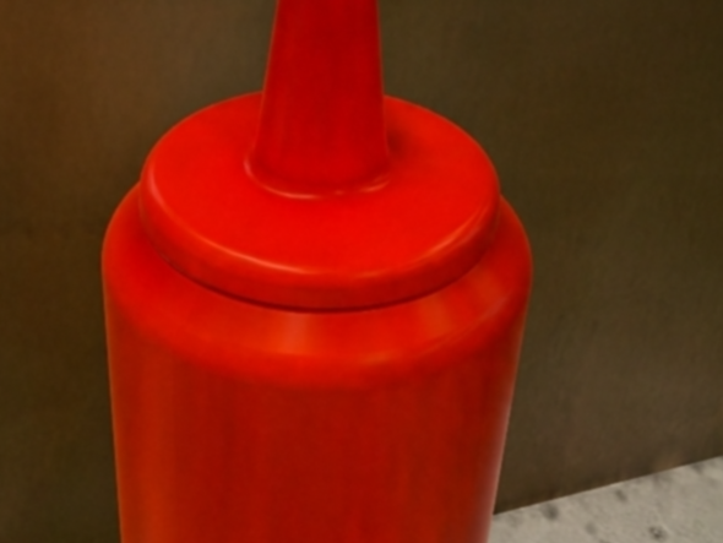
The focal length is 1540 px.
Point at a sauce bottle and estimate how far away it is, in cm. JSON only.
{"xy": [355, 391], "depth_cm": 11.2}
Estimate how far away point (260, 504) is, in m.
0.120
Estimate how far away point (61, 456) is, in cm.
21.0
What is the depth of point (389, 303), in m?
0.112
